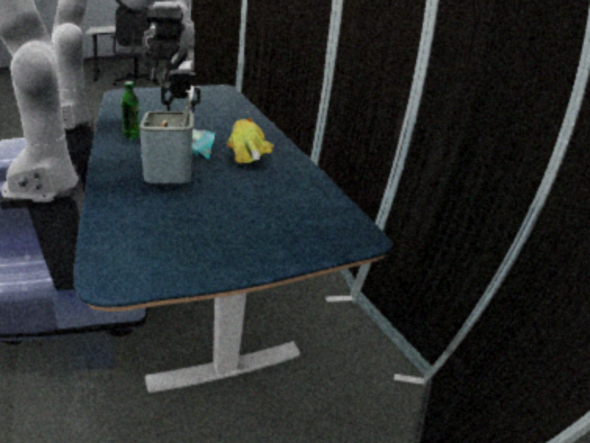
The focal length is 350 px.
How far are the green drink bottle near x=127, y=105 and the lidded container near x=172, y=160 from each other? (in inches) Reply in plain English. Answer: A string stretched from the green drink bottle near x=127, y=105 to the lidded container near x=172, y=160 would measure 14.0 in.
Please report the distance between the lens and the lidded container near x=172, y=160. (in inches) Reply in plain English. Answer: Along the camera's viewing axis, the lidded container near x=172, y=160 is 33.6 in out.
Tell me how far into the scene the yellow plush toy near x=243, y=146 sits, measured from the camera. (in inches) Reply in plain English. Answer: The z-distance from the camera to the yellow plush toy near x=243, y=146 is 39.9 in.
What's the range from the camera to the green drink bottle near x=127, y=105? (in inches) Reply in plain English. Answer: The green drink bottle near x=127, y=105 is at a depth of 39.7 in.
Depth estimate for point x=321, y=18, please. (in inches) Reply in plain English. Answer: Seen from the camera, point x=321, y=18 lies at a depth of 59.4 in.
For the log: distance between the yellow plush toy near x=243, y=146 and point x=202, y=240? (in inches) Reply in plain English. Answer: Straight-line distance, the yellow plush toy near x=243, y=146 to point x=202, y=240: 15.1 in.
